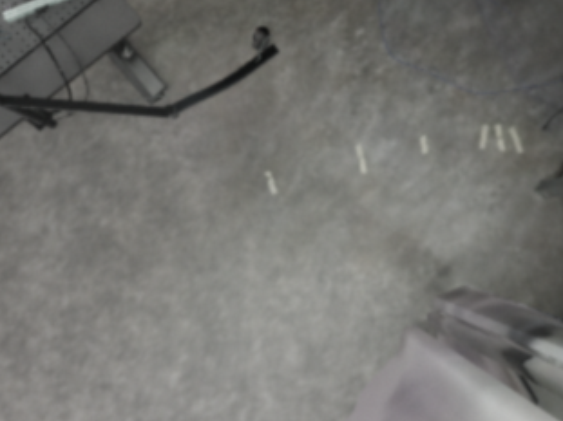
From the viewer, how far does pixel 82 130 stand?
269.7 centimetres

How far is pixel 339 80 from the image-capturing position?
270.7cm

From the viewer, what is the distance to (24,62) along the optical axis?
1.895 metres

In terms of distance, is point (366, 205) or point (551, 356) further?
point (366, 205)

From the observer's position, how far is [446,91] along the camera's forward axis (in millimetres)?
2708

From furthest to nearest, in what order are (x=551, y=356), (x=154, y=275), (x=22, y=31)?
(x=154, y=275), (x=22, y=31), (x=551, y=356)

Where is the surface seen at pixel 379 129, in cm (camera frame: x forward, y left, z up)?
(270.3, -41.4, 34.8)

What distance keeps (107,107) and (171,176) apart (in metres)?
1.106

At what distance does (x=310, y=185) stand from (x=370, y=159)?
0.274 m

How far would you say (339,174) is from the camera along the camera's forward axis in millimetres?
2699

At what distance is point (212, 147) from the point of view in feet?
8.852

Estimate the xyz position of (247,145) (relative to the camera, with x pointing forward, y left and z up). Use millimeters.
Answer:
(2699, 145, 278)

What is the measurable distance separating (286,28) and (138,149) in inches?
32.00

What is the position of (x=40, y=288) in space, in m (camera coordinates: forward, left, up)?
(2.683, 0.988, -0.314)

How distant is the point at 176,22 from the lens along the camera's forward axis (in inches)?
106.64

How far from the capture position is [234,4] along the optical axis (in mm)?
2712

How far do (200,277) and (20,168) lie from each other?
2.867 ft

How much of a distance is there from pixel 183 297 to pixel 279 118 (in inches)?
33.25

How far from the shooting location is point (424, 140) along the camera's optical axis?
8.868 feet

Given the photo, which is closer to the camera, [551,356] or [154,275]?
[551,356]

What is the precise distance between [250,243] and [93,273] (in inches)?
25.96

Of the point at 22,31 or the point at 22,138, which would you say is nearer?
the point at 22,31

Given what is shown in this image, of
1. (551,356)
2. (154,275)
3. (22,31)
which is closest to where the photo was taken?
(551,356)
